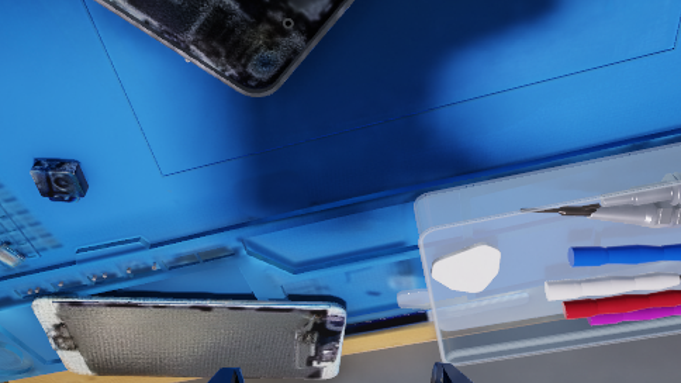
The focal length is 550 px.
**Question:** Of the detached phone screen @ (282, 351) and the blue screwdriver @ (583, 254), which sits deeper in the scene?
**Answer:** The detached phone screen.

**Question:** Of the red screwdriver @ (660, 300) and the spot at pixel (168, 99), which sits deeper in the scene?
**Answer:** The red screwdriver @ (660, 300).

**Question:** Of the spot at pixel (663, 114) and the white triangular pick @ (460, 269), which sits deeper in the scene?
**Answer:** The white triangular pick @ (460, 269).

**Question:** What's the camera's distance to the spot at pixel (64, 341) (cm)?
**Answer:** 27.3 centimetres.

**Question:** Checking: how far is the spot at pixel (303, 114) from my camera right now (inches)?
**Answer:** 7.8 inches.

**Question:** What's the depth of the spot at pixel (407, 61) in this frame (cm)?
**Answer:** 18.6 centimetres.

